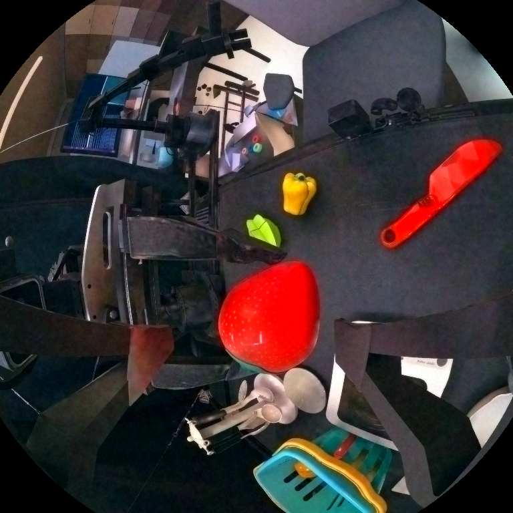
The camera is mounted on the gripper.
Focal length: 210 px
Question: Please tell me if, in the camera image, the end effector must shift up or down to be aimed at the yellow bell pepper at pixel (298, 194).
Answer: up

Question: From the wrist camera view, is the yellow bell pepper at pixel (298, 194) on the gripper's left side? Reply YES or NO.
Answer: NO

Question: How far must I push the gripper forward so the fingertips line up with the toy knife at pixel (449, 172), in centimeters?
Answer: ~6.5 centimeters

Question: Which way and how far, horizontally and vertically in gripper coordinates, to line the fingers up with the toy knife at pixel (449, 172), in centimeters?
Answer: 21.3 centimeters right; 12.3 centimeters up

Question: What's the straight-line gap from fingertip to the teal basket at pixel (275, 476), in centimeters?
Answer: ~44.5 centimeters

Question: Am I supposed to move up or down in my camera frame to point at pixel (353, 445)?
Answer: down

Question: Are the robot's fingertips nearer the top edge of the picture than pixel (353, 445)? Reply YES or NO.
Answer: YES

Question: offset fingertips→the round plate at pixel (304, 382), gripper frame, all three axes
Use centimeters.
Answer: 9.1 centimeters right; 20.2 centimeters down; 23.3 centimeters forward

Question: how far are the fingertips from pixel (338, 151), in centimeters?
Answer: ~28.2 centimeters

